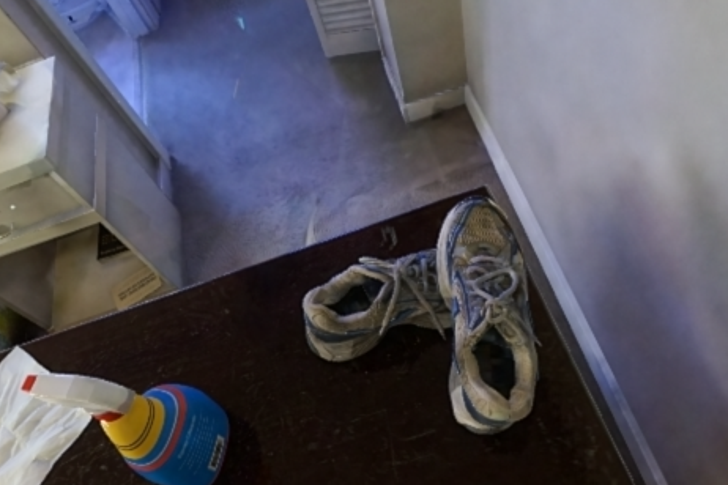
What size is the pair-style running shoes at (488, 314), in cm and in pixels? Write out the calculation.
Real span ≈ 26.6 cm
Opposite edges: (475, 195), (502, 431)
Apparent span = √((502 - 475)² + (431 - 195)²) = 238 px
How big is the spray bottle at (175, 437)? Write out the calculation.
Real span ≈ 12.9 cm
Opposite edges: (134, 470), (218, 404)
Apparent span = √((218 - 134)² + (470 - 404)²) = 107 px
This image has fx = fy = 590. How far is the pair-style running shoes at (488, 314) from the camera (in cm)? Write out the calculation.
Distance from the camera = focal length × real span / apparent span = 590 × 26.6 / 238 = 65.9 cm
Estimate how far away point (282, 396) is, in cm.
77.0
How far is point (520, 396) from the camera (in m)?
0.602
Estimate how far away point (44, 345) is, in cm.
89.9
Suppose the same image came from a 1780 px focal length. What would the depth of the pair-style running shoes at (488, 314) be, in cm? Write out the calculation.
Distance from the camera = focal length × real span / apparent span = 1780 × 26.6 / 238 = 198.9 cm
